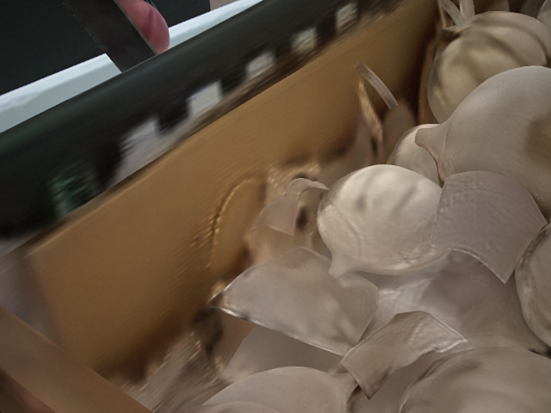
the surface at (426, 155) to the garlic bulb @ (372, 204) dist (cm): 4.3
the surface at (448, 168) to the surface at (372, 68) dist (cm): 5.0
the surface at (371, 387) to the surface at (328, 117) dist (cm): 9.4
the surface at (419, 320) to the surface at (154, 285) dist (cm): 7.4
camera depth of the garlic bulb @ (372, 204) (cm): 22.5
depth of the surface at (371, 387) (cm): 18.7
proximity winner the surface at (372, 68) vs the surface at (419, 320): surface at (419, 320)
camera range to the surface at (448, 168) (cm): 22.5
